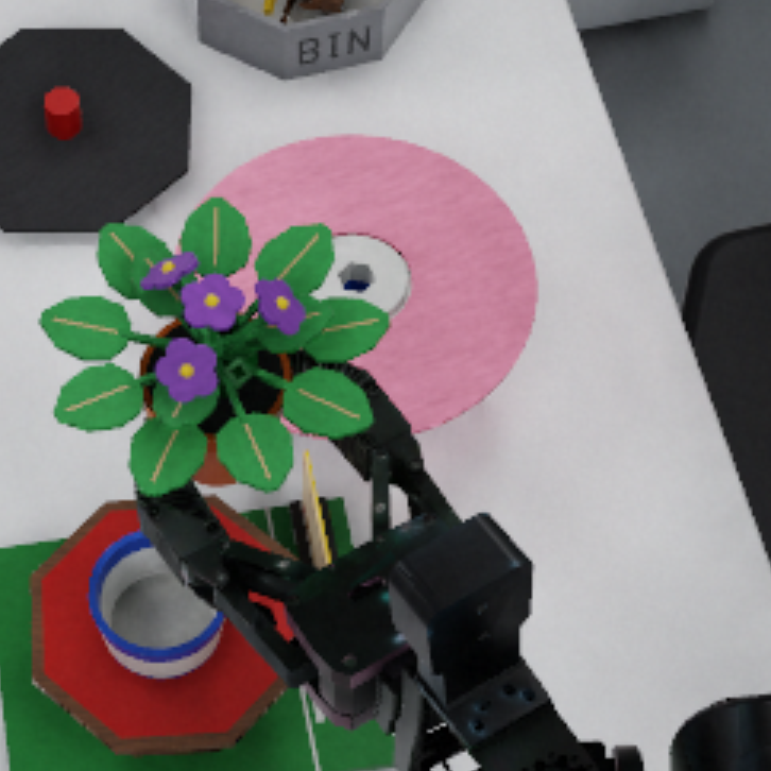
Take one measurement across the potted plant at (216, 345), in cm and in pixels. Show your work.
Real span ≈ 13.7 cm
Endpoints: (64, 350), (378, 341)
Span in the image = √((378 - 64)² + (350 - 341)²) = 314 px
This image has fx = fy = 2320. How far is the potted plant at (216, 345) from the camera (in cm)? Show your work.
Distance from the camera = focal length × real span / span in the image = 2320 × 13.7 / 314 = 101.2 cm
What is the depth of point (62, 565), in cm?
117.7
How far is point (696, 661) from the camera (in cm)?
118.7
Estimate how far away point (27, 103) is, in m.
1.396
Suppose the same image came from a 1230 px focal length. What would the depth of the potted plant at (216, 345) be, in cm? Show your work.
Distance from the camera = focal length × real span / span in the image = 1230 × 13.7 / 314 = 53.7 cm
